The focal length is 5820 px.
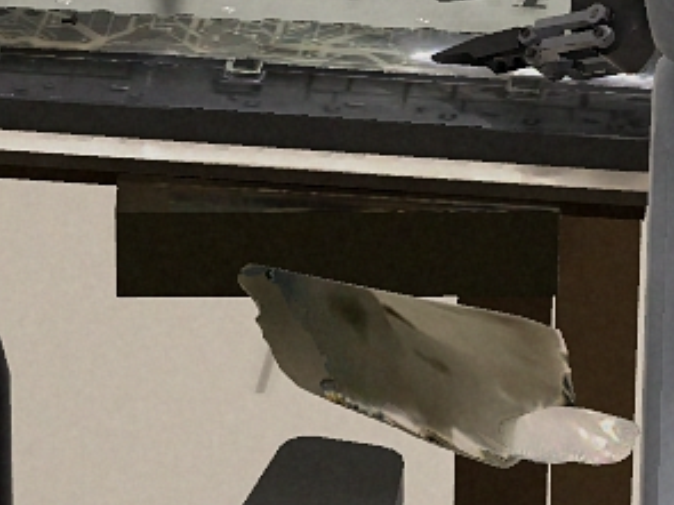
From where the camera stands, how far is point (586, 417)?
2.833 metres

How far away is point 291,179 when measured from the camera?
9.522 ft

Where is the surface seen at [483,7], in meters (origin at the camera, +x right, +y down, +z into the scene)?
(0.075, -0.125, 2.986)

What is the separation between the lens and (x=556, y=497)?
11.658ft

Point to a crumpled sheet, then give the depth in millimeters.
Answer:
(437, 348), 2866 millimeters

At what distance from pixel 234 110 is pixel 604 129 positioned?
185 millimetres

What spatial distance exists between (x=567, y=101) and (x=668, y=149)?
0.293 m

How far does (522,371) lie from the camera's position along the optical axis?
2.863m

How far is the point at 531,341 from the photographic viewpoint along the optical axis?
113.55 inches

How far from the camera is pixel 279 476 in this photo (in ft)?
8.663

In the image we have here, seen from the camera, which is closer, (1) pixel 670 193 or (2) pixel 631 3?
(1) pixel 670 193

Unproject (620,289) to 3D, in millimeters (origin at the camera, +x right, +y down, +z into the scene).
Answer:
(170, 22, 3483)

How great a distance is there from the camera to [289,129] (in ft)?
9.545

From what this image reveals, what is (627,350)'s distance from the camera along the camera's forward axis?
11.493 ft

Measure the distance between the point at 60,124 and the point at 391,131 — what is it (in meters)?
0.168

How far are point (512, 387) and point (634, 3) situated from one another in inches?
7.79
